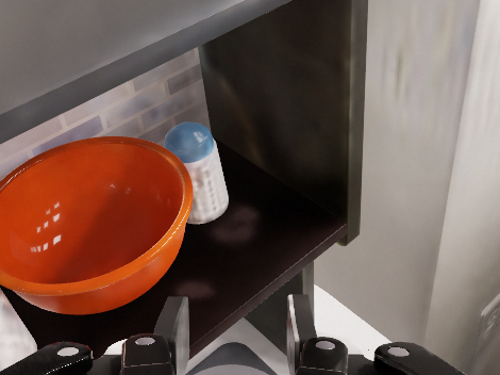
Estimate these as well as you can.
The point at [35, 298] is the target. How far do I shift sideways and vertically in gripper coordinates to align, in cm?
left 9.5 centimetres, down 1.7 centimetres

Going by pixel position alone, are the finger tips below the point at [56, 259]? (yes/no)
yes

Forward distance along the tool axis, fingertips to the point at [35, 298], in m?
roughly 0.074 metres

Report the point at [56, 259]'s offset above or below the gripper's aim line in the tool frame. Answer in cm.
down 1.5 centimetres

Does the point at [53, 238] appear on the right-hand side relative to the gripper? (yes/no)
no

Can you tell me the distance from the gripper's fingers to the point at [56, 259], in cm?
roughly 16.7 centimetres

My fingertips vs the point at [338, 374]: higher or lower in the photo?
higher

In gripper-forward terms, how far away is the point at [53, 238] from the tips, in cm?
roughly 13.8 centimetres

